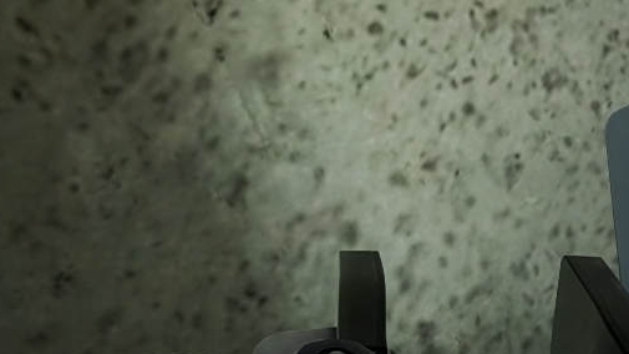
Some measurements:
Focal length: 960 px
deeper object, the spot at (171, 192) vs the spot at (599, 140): spot at (599, 140)
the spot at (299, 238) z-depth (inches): 9
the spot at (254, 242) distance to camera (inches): 9
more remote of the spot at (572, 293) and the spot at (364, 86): spot at (364, 86)
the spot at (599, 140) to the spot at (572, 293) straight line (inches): 5
